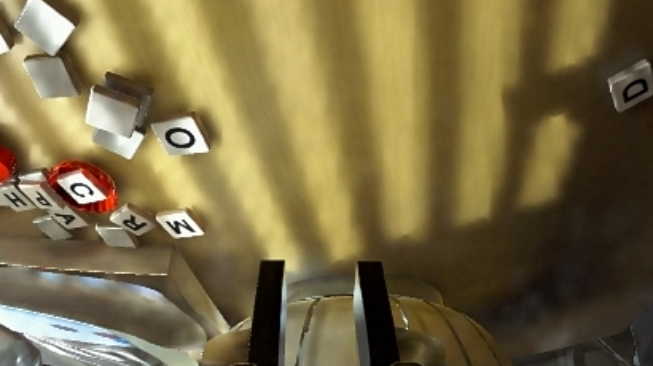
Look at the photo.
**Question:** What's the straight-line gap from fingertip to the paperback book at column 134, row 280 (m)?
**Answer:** roughly 0.137 m

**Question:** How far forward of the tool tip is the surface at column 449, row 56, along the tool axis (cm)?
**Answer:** roughly 4.1 cm

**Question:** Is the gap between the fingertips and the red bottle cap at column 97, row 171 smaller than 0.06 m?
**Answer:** no

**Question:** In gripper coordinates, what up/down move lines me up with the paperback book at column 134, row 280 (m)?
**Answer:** 0.071 m down

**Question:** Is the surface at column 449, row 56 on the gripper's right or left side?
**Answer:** right

